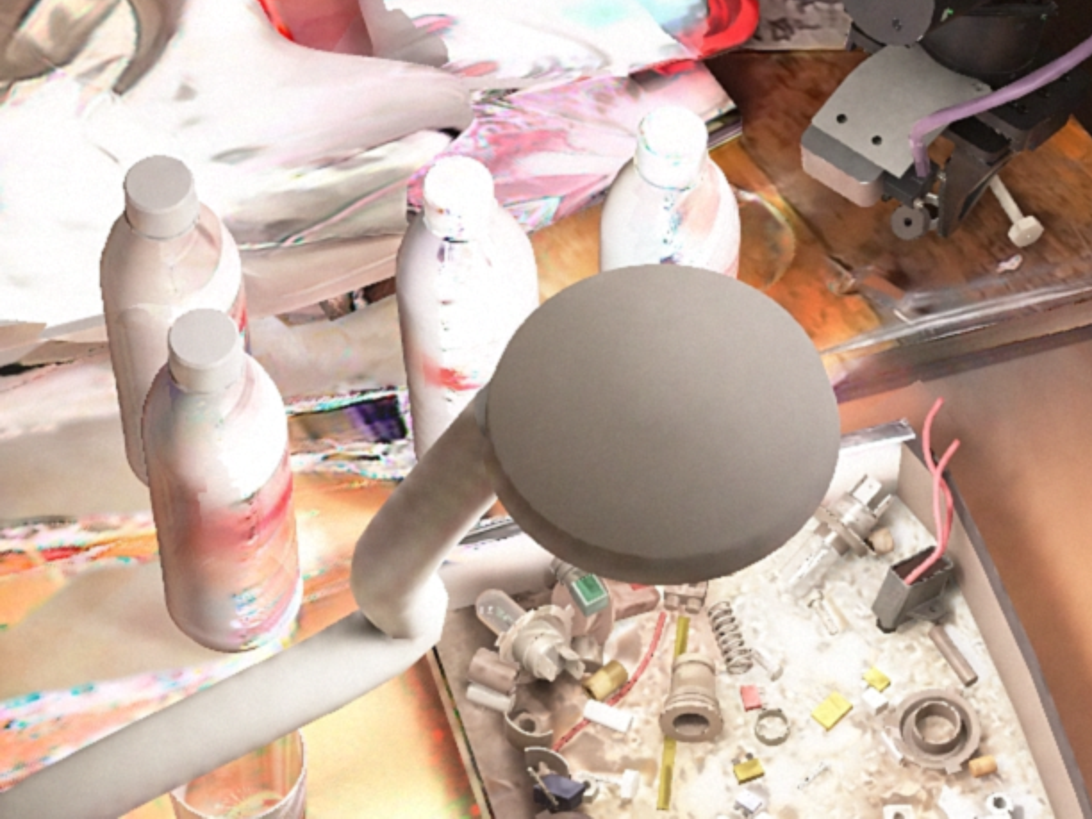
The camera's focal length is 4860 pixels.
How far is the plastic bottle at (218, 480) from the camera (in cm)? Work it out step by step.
Actual size ≈ 6.3 cm
Opposite edges: (148, 488), (292, 472)
Size in the image = √((292 - 148)² + (488 - 472)²) = 145 px
Distance from the camera = focal length × actual size / size in the image = 4860 × 6.3 / 145 = 211.2 cm
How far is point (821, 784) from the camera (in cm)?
217.9
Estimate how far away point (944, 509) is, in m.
2.225
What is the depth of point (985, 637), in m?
2.217
